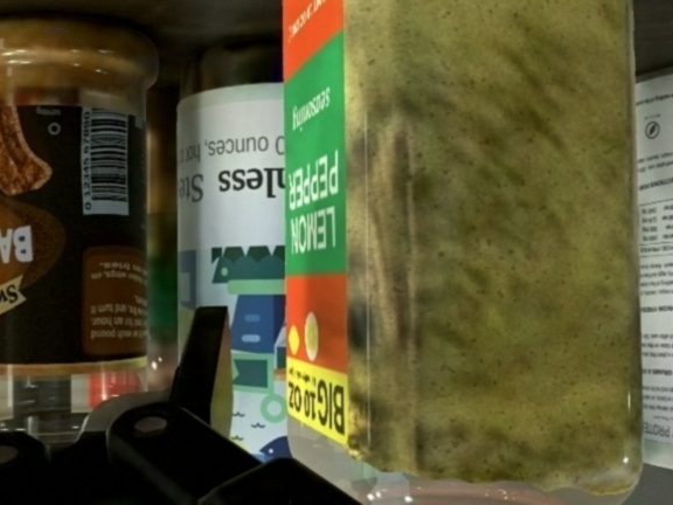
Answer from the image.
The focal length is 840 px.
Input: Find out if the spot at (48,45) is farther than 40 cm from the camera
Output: no
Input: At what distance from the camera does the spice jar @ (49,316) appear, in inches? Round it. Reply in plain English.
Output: From the lens, the spice jar @ (49,316) is about 9 in away.
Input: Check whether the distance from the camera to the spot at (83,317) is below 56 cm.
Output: yes
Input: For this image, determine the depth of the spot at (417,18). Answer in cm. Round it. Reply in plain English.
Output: The spot at (417,18) has a depth from the camera of 14 cm.
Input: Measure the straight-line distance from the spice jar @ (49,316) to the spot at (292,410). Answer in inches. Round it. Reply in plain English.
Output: The real-world distance between the spice jar @ (49,316) and the spot at (292,410) is approximately 3 in.
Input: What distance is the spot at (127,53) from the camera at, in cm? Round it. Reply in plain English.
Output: Relative to the camera, the spot at (127,53) sits at a depth of 24 cm.
